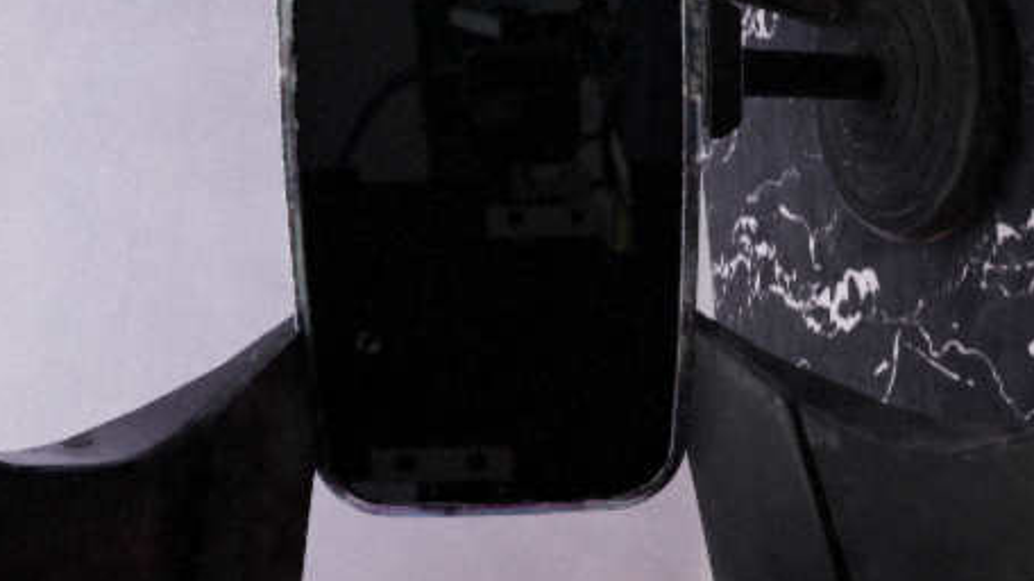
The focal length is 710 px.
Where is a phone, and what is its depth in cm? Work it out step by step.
Location: (540, 386)
Edges: (281, 133), (700, 122)
Size in pixels = sqrt((700 - 281)^2 + (133 - 122)^2) = 419 px
Actual size: about 7.5 cm
Depth = focal length * actual size / size in pixels = 710 * 7.5 / 419 = 12.7 cm
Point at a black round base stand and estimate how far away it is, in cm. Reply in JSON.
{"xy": [903, 30], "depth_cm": 19.4}
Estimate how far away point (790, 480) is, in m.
0.089
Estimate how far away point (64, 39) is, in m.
0.499
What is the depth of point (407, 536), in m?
0.448
